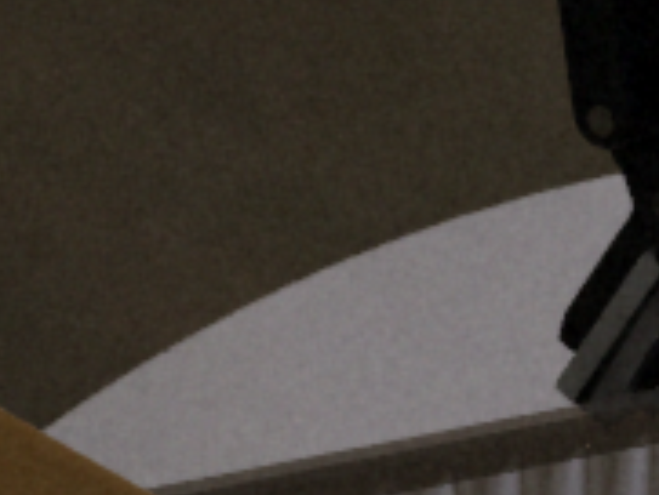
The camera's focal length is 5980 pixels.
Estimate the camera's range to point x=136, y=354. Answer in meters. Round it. That's 2.6 metres.
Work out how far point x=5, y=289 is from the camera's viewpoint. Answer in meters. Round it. The depth is 2.6 metres.
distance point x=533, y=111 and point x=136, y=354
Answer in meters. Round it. My estimate is 0.2 metres.
